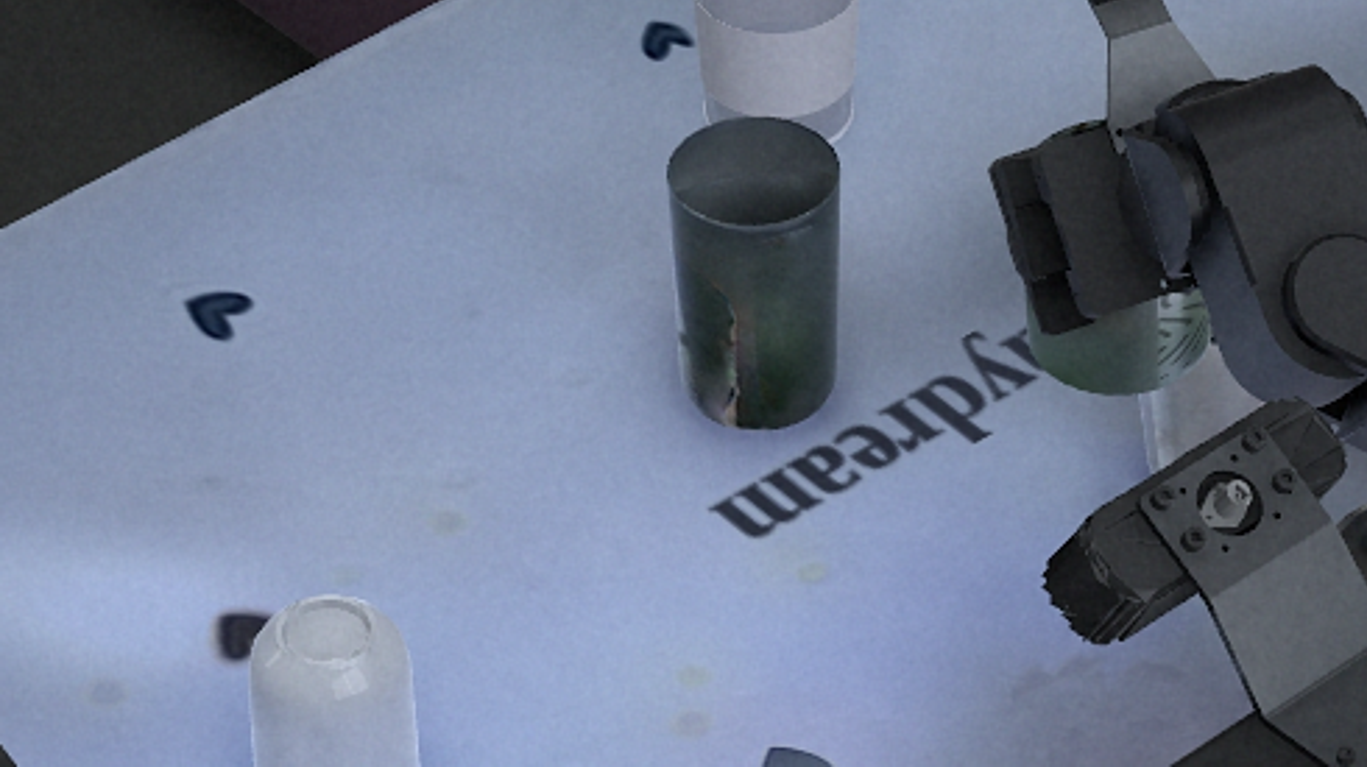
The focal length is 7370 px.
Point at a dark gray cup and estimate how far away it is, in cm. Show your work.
Pixel: (765, 188)
Opposite edges: (753, 117), (753, 431)
Apparent size = 431 - 117 = 314 px
True size: about 12.7 cm
Depth = focal length * true size / apparent size = 7370 * 12.7 / 314 = 298.1 cm
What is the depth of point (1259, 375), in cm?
259.3
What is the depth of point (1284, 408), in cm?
217.7
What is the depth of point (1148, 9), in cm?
268.4
